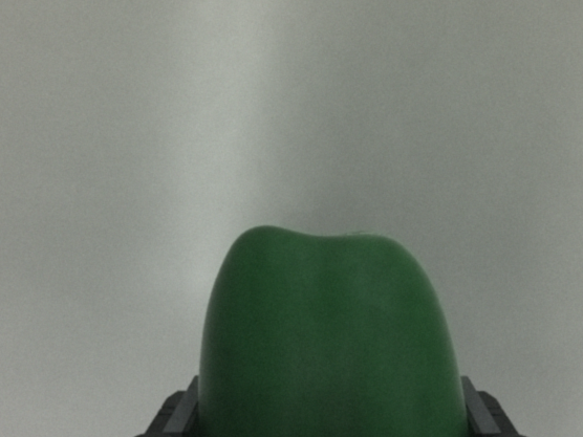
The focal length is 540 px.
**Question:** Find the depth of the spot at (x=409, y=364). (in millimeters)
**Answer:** 125 mm.

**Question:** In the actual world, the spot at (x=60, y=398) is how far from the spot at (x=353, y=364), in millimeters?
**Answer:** Looks like 219 mm.

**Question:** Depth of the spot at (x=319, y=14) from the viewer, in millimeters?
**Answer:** About 248 mm.

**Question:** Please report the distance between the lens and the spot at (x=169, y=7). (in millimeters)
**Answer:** Roughly 253 mm.

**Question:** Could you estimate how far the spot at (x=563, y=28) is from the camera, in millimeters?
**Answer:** Somewhere near 239 mm.

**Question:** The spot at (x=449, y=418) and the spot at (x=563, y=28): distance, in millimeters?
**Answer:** Best guess: 193 mm.

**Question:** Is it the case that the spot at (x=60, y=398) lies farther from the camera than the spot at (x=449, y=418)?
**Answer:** Yes.

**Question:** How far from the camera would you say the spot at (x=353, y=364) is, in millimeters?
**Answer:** Its depth is about 123 mm.

